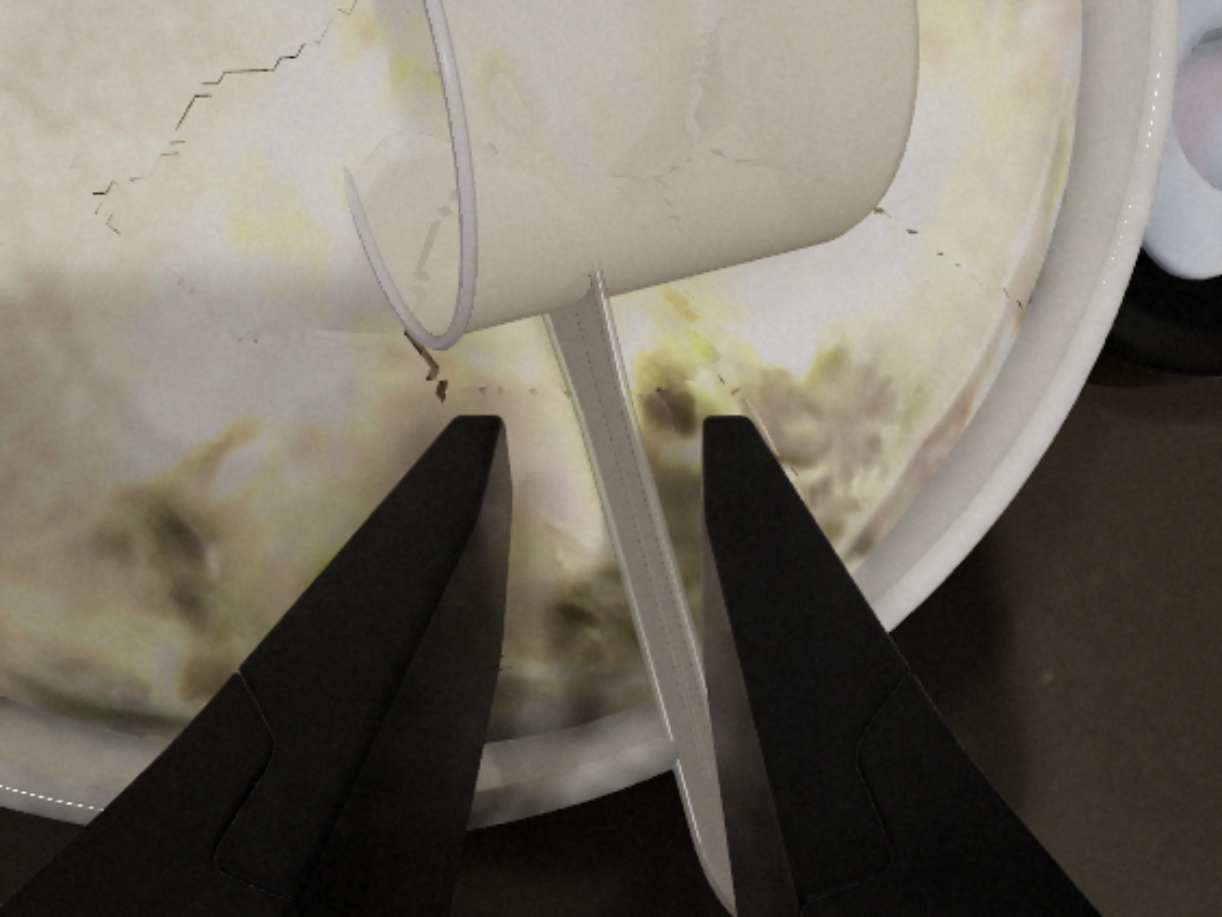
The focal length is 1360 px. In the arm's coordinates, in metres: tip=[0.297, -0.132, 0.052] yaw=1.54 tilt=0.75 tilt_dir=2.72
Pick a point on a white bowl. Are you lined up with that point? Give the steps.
White bowl: pixel (1106, 228)
Spot straight below the gripper: (571, 450)
Gap right in the picture ≈ 0.056 m
Gap up in the picture ≈ 0.022 m
Picture right, in the arm's axes = (cos(yaw), sin(yaw)) = (cos(1.54), sin(1.54)) = (0.031, 1.000)
Picture up, in the arm's axes = (-sin(yaw), cos(yaw)) = (-1.000, 0.031)
Move = gap right · picture right + gap up · picture up = 0.056 · (0.031, 1.000) + 0.022 · (-1.000, 0.031) = (-0.020, 0.057) m
New position = tip + move = (0.297, -0.132) + (-0.020, 0.057) = (0.277, -0.075) m
Length of the move = √((-0.020)² + 0.057²) = 0.060 m
Lined up (within 0.02 m)? 0.060 ≥ 0.02, so no
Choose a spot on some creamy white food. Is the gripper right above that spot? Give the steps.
Creamy white food: pixel (262, 241)
Spot straight below the gripper: (571, 450)
Gap right in the picture ≈ -0.028 m
Gap up in the picture ≈ 0.020 m
Picture right, in the arm's axes = (cos(yaw), sin(yaw)) = (cos(1.54), sin(1.54)) = (0.031, 1.000)
Picture up, in the arm's axes = (-sin(yaw), cos(yaw)) = (-1.000, 0.031)
Move = gap right · picture right + gap up · picture up = -0.028 · (0.031, 1.000) + 0.020 · (-1.000, 0.031) = (-0.021, -0.027) m
New position = tip + move = (0.297, -0.132) + (-0.021, -0.027) = (0.276, -0.159) m
Length of the move = √((-0.021)² + (-0.027)²) = 0.034 m
Lined up (within 0.02 m)? 0.034 ≥ 0.02, so no
